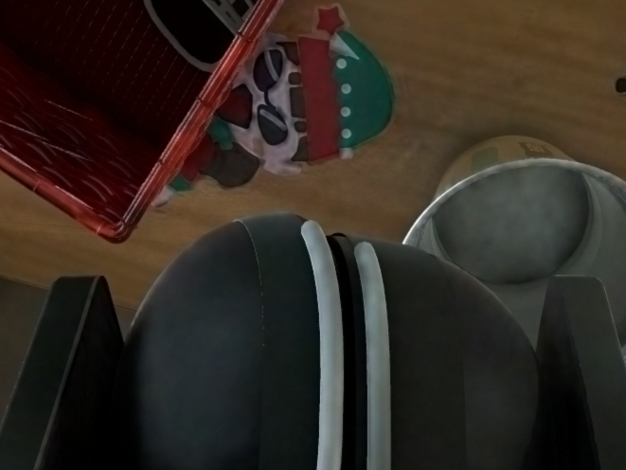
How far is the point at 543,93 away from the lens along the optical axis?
393mm

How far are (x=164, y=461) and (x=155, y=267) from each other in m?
0.34

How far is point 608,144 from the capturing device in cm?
39.5

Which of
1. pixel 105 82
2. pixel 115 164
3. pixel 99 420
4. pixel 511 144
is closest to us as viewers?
pixel 99 420

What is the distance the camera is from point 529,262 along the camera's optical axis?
412 millimetres

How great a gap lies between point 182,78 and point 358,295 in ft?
1.05

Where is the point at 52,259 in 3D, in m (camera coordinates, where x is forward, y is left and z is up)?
(0.446, 0.125, -0.012)

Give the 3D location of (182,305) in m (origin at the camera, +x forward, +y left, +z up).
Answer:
(0.113, 0.016, -0.009)

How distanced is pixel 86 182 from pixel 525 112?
18.7 cm

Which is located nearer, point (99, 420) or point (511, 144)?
point (99, 420)

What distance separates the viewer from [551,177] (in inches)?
15.74

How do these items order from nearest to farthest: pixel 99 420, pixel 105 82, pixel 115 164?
pixel 99 420 → pixel 115 164 → pixel 105 82

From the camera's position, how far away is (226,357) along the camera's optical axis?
0.10 m

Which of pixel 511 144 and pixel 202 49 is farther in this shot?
pixel 202 49

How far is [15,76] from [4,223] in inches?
3.10

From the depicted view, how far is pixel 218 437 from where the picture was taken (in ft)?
0.33

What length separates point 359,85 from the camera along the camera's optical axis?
403mm

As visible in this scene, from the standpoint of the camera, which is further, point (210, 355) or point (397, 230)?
point (397, 230)

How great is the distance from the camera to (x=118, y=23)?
408 mm

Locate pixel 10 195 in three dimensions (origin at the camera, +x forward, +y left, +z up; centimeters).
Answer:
(44.0, 14.3, 1.9)

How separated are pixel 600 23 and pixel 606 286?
11.4 centimetres

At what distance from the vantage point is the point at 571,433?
11.1cm
